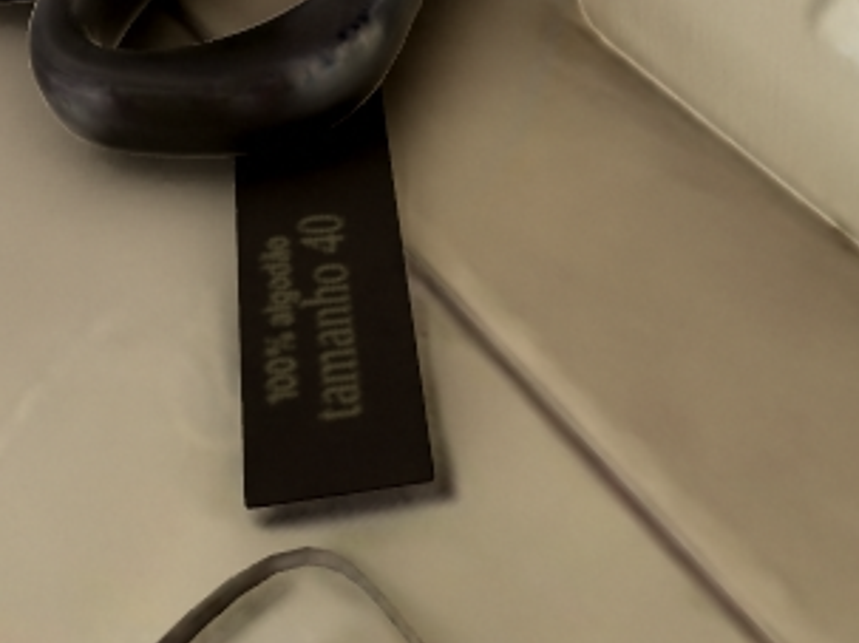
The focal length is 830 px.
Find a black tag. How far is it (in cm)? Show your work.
Location: (347, 276)
Opposite edges: (238, 308), (407, 284)
Size in the image = sqrt((407 - 238)**2 + (308 - 284)**2) = 171 px
Physical size ~ 1.6 cm
Distance = focal length * physical size / size in the image = 830 * 1.6 / 171 = 7.8 cm
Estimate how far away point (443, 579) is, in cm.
6.8
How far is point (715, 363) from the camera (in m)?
0.08
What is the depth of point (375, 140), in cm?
8.8
